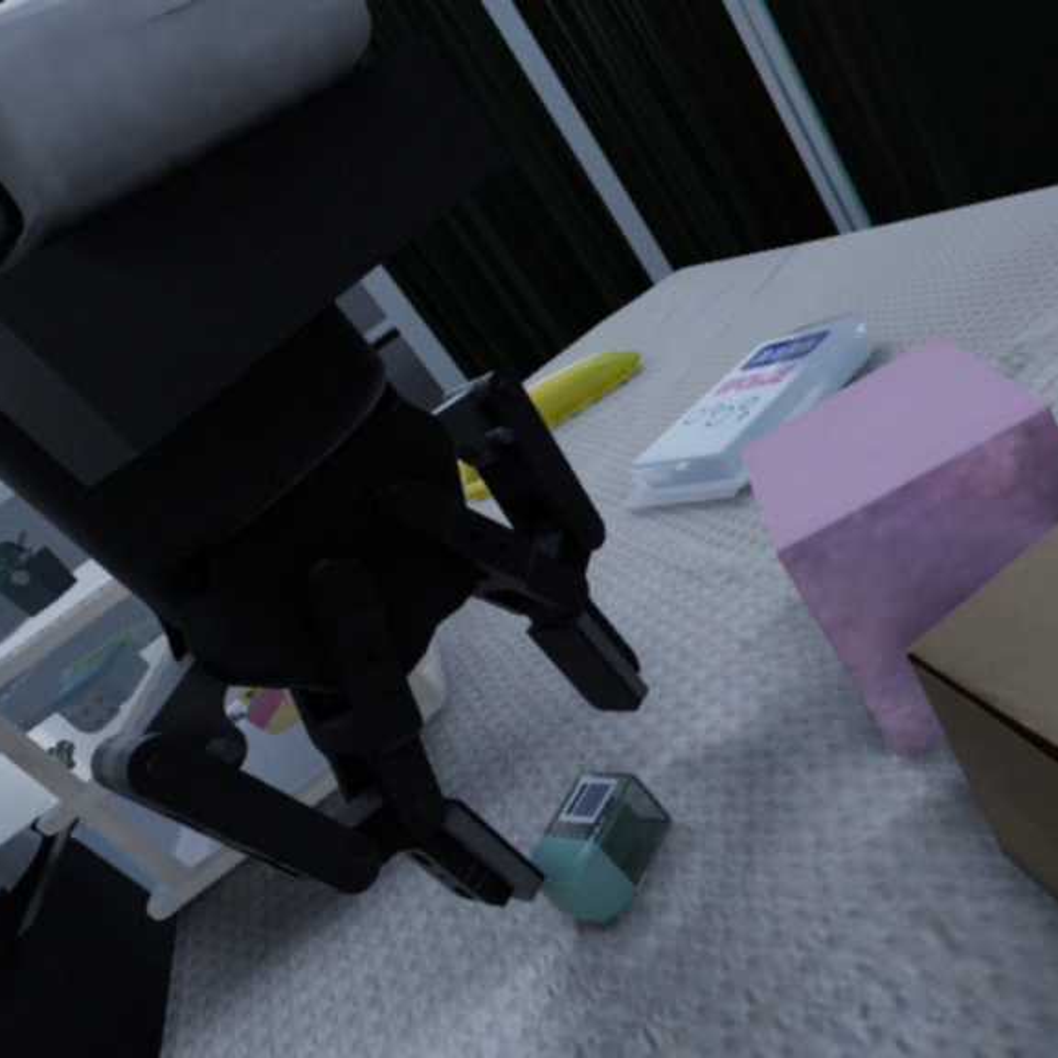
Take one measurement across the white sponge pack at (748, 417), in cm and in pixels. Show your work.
Real size ≈ 14.8 cm
Edge pixels: (653, 506), (863, 311)
Size in the image = √((863 - 653)² + (506 - 311)²) = 287 px
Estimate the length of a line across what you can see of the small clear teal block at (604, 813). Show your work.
Real size ≈ 3.0 cm
Edge pixels: (567, 793), (659, 845)
Size in the image = √((659 - 567)² + (845 - 793)²) = 106 px
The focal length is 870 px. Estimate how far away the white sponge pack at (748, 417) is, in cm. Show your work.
Depth = focal length × real size / size in the image = 870 × 14.8 / 287 = 44.9 cm
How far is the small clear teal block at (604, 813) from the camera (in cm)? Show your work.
Depth = focal length × real size / size in the image = 870 × 3.0 / 106 = 24.6 cm
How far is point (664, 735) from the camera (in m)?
0.29
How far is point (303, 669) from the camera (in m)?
0.19
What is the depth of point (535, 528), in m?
0.27
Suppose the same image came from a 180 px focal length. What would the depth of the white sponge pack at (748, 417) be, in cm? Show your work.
Depth = focal length × real size / size in the image = 180 × 14.8 / 287 = 9.3 cm
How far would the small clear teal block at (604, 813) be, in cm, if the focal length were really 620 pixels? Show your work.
Depth = focal length × real size / size in the image = 620 × 3.0 / 106 = 17.5 cm
